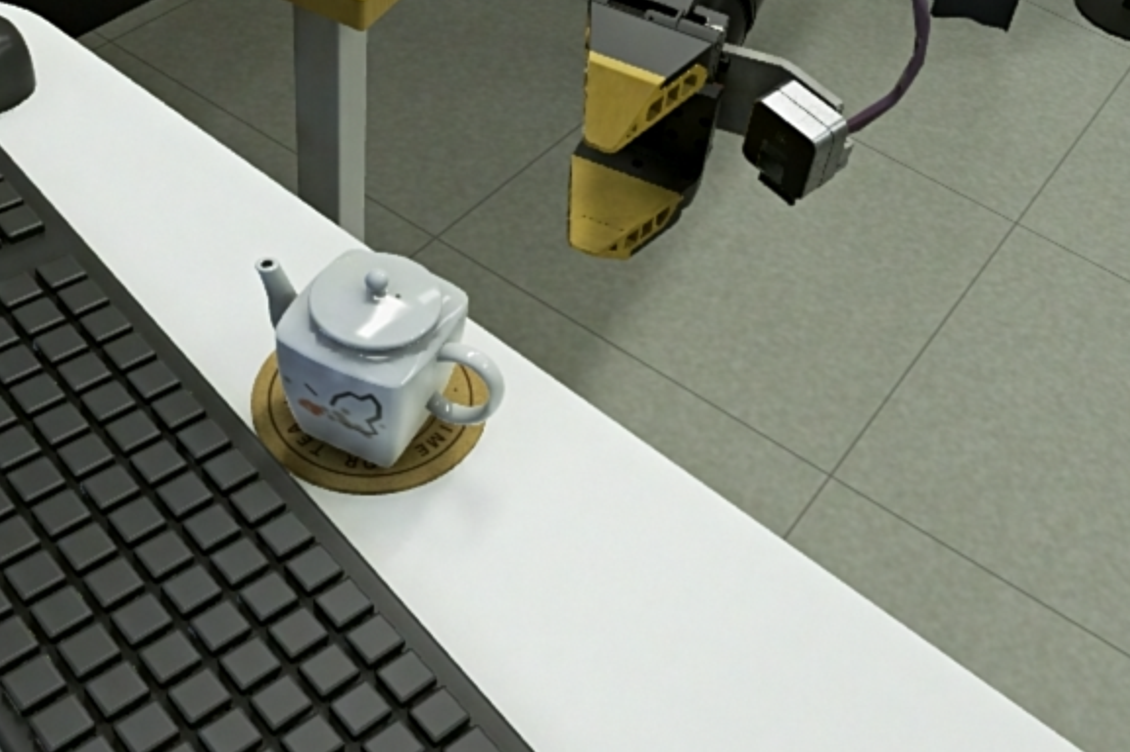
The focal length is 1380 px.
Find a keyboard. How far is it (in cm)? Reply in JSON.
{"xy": [36, 412], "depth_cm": 54.1}
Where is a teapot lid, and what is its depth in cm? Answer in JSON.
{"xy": [404, 302], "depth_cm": 53.2}
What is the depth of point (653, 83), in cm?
59.4
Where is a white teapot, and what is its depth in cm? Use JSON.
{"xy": [357, 398], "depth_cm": 52.8}
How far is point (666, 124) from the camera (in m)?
0.685
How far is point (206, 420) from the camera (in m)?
0.551
